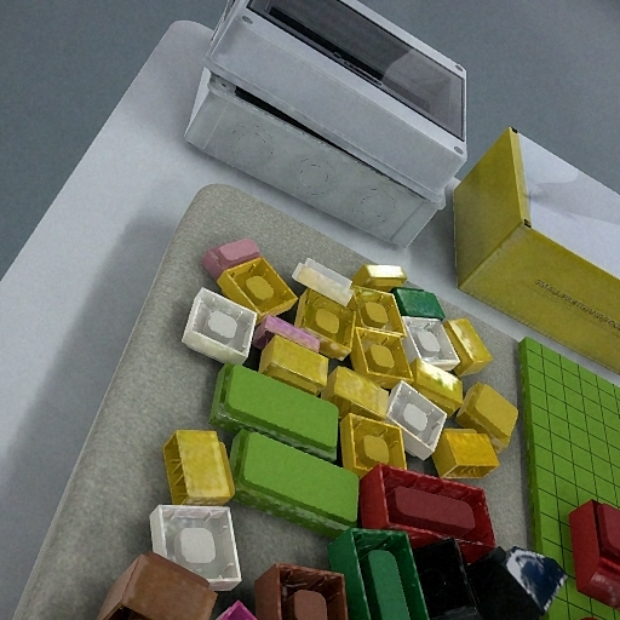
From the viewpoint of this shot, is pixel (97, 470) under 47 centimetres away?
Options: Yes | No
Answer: Yes
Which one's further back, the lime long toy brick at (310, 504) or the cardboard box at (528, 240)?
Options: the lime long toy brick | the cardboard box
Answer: the cardboard box
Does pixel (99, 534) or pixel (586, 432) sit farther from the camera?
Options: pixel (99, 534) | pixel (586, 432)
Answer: pixel (586, 432)
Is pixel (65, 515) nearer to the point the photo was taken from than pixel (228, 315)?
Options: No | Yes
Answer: Yes
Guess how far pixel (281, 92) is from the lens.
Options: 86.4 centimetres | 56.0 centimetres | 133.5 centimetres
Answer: 56.0 centimetres
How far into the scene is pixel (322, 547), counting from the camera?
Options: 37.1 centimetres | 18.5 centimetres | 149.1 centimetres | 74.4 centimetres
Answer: 37.1 centimetres
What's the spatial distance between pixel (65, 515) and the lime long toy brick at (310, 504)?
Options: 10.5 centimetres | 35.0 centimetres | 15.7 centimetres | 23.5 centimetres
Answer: 10.5 centimetres
